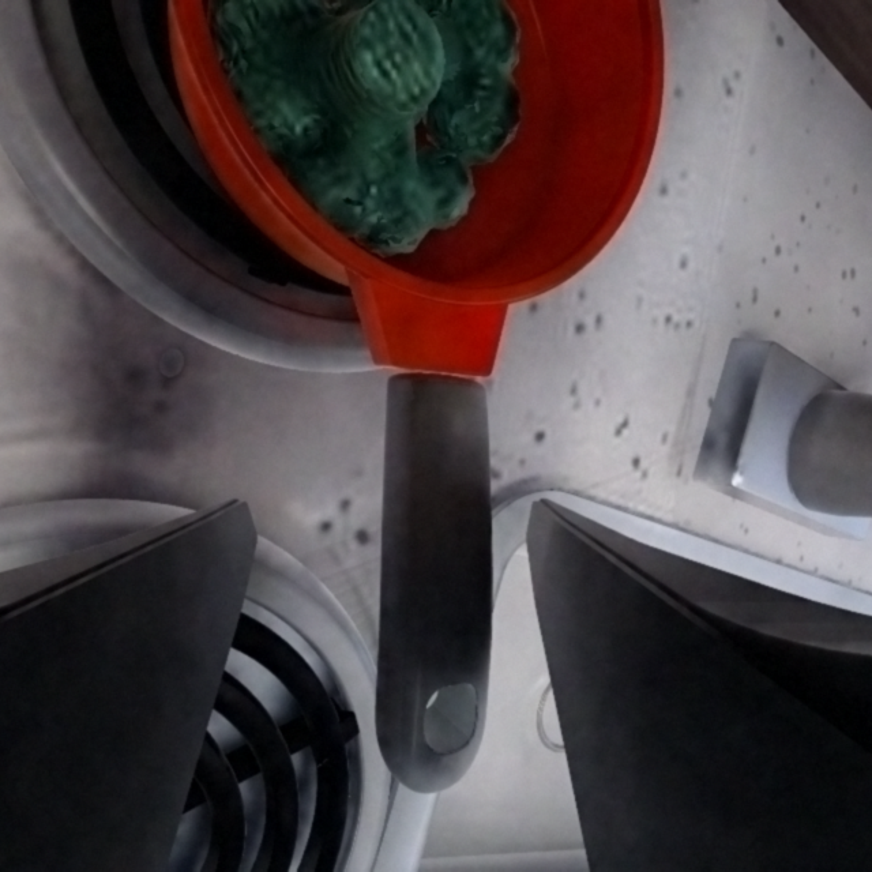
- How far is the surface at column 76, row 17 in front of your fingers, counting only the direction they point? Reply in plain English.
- The along-axis distance from the fingertips to the surface at column 76, row 17 works out to 0.046 meters.
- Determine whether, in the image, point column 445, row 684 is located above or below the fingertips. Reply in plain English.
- In the image, point column 445, row 684 is below the fingertips.
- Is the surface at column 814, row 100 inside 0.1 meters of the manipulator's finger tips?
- nope
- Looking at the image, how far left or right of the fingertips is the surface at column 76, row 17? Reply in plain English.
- Taken left-right from the claw, the surface at column 76, row 17 is located 0.049 meters left.
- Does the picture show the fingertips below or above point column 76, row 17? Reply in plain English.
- In the picture, the fingertips are below point column 76, row 17.
